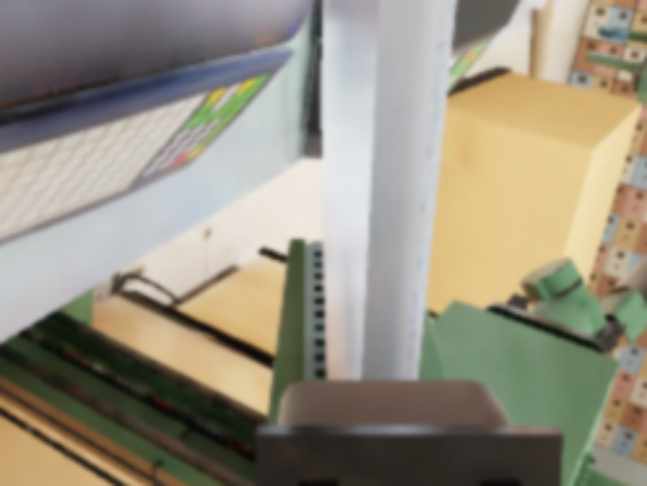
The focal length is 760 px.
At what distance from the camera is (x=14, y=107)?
377mm

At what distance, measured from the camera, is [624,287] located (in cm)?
120.4

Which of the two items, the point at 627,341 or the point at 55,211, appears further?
the point at 627,341

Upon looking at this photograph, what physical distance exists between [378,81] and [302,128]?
2.687 ft

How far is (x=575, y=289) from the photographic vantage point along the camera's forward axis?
109.0cm

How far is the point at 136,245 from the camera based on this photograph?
69.3 centimetres

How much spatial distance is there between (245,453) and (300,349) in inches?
36.37

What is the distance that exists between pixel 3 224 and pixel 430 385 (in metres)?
0.446

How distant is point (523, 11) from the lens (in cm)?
154.1

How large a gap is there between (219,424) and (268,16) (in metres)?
0.725

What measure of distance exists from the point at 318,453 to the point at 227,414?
106.1 cm

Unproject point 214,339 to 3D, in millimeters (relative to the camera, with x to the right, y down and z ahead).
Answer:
(-267, 233, 1856)

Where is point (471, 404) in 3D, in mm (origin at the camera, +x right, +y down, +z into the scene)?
(15, 16, 78)

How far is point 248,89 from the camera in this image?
56.2cm

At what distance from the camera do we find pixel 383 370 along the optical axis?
10.8cm

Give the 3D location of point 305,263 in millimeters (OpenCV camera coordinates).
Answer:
(-4, 4, 160)

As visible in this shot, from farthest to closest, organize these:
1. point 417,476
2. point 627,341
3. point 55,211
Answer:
point 627,341 → point 55,211 → point 417,476

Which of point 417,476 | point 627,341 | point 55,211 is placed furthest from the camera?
point 627,341

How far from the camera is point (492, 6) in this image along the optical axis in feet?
3.075

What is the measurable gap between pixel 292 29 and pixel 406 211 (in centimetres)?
48.9

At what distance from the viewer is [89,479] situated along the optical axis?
140.1 cm
